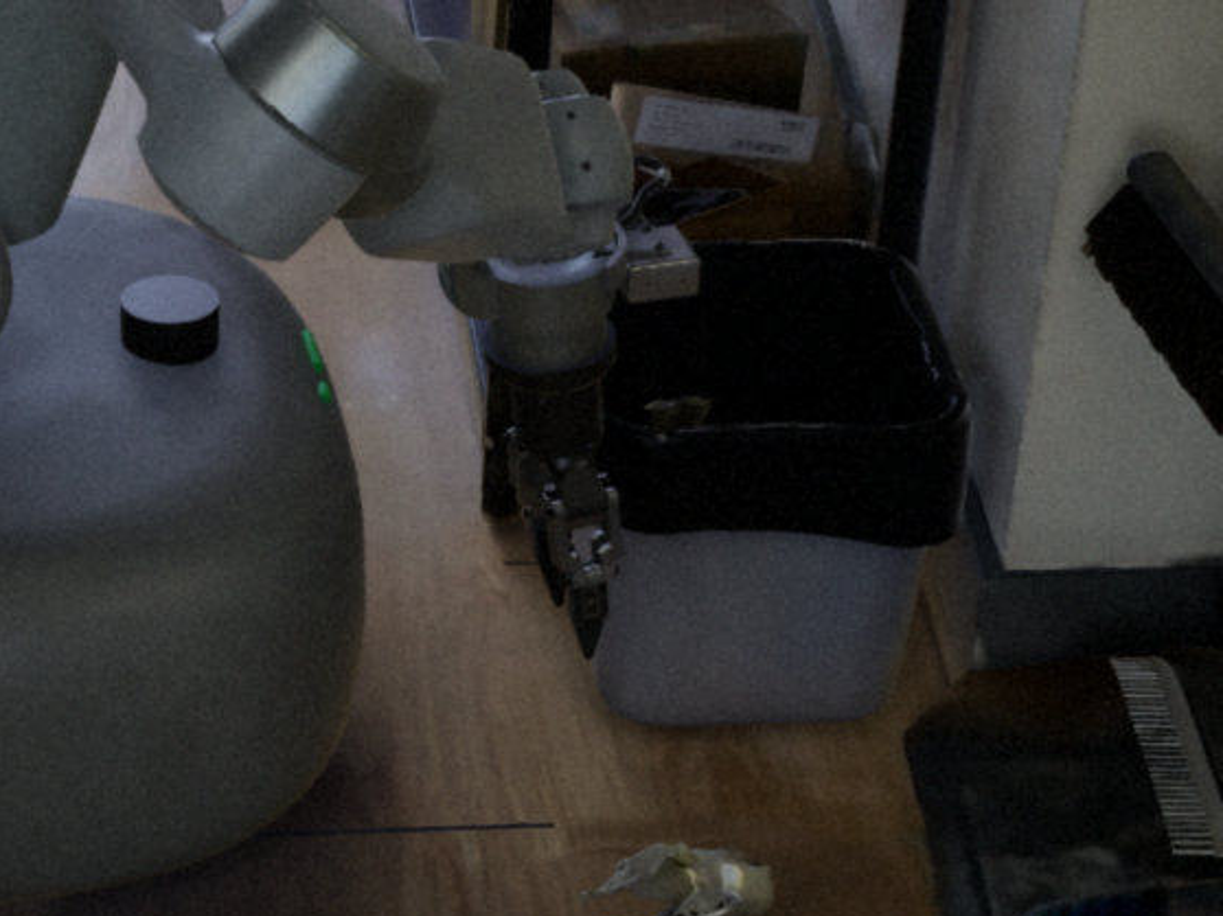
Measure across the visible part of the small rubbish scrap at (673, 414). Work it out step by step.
True size ≈ 4.2 cm
Edge pixels: (646, 419), (709, 409)
Size in pixels = √((709 − 646)² + (419 − 409)²) = 64 px
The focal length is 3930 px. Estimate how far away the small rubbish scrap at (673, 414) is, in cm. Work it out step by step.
Depth = focal length × true size / size in pixels = 3930 × 4.2 / 64 = 257.9 cm
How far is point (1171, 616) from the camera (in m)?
2.52
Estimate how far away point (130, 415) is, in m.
2.32
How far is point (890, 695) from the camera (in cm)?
256.7
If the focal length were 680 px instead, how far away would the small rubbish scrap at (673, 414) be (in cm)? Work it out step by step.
Depth = focal length × true size / size in pixels = 680 × 4.2 / 64 = 44.6 cm
